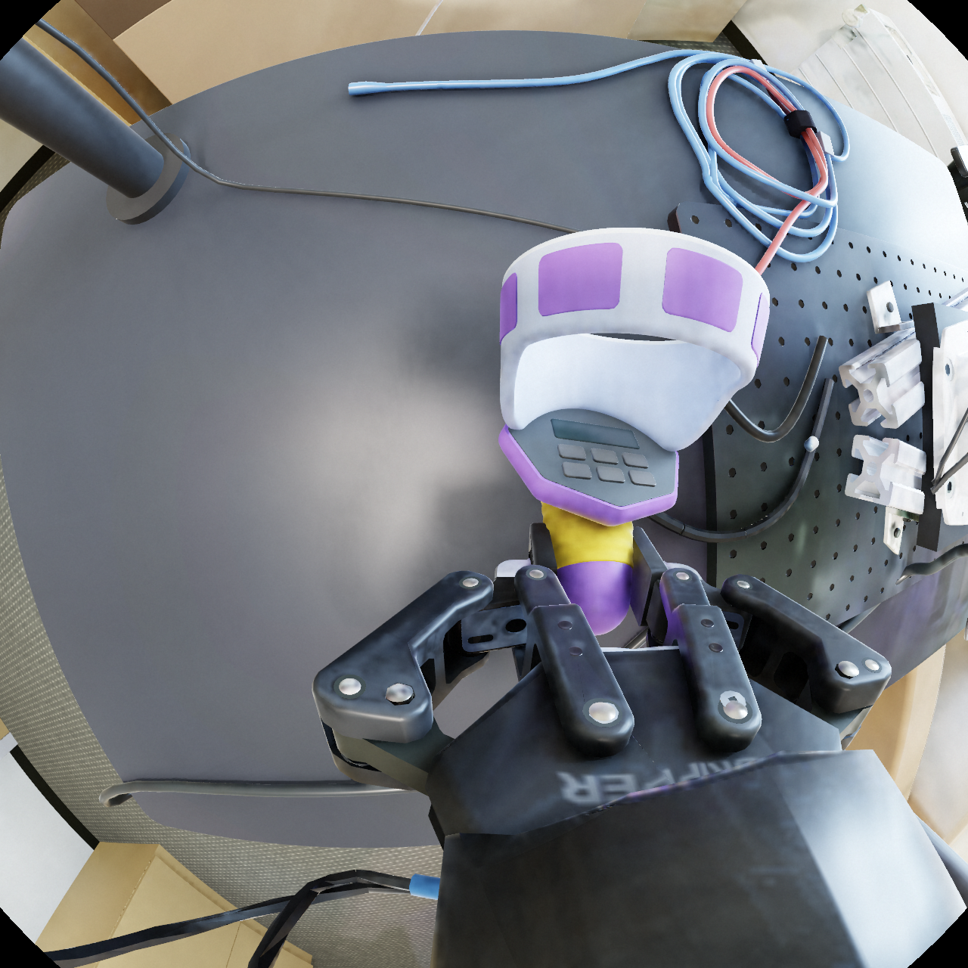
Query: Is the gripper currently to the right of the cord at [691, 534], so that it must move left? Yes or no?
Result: no
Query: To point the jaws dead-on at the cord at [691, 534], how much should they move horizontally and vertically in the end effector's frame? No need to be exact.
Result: right by 0.07 meters, down by 0.02 meters
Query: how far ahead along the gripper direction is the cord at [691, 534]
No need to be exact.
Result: 0.05 meters
